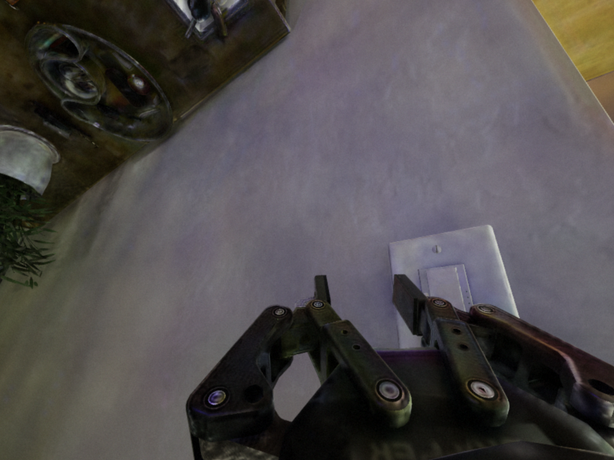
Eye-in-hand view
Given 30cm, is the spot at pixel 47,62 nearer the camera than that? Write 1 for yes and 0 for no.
0
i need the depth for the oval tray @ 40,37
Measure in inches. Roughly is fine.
21in
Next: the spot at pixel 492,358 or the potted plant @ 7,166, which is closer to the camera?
the spot at pixel 492,358
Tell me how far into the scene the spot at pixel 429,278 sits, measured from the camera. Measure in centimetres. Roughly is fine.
19cm
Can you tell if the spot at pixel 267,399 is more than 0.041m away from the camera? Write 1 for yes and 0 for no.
1
